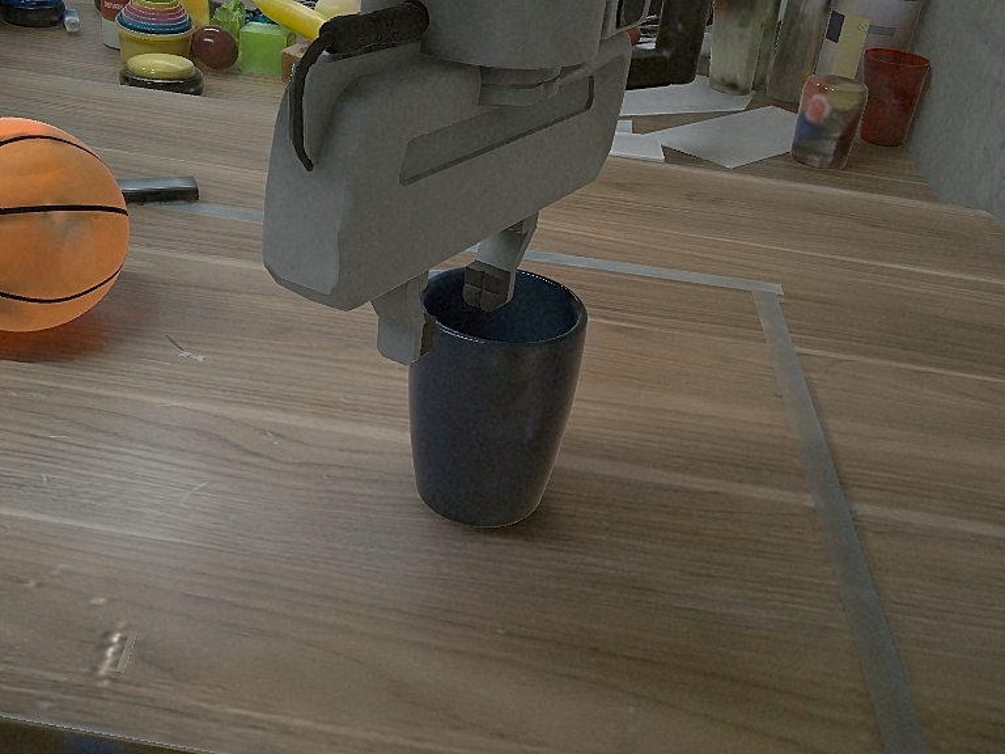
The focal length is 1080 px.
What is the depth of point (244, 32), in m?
1.300
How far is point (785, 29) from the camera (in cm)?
141.8
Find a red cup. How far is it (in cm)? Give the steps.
Position in the image: (886, 97)
Edges: (893, 146), (896, 49)
Apparent size = sqrt((896 - 893)^2 + (146 - 49)^2) = 97 px
True size: about 12.5 cm
Depth = focal length * true size / apparent size = 1080 * 12.5 / 97 = 139.2 cm
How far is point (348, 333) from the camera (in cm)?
67.1
